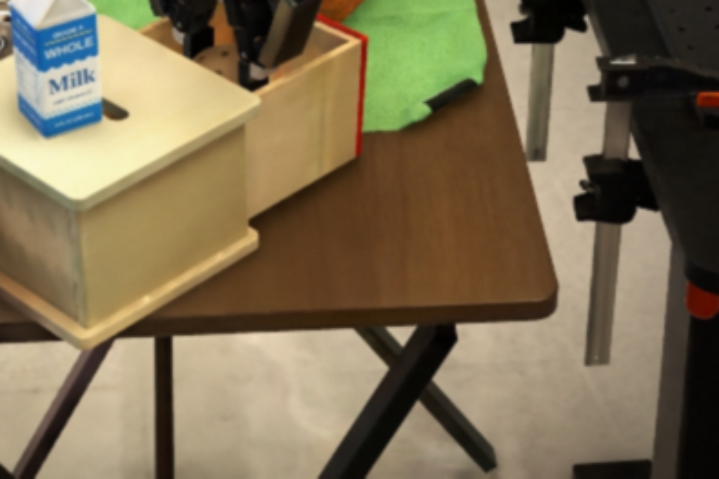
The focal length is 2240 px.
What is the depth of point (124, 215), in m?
1.31
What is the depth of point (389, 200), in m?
1.44
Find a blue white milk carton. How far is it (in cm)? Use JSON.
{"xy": [73, 57], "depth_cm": 129.3}
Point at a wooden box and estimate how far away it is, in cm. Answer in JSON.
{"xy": [89, 249], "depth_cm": 129.7}
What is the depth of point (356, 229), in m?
1.42
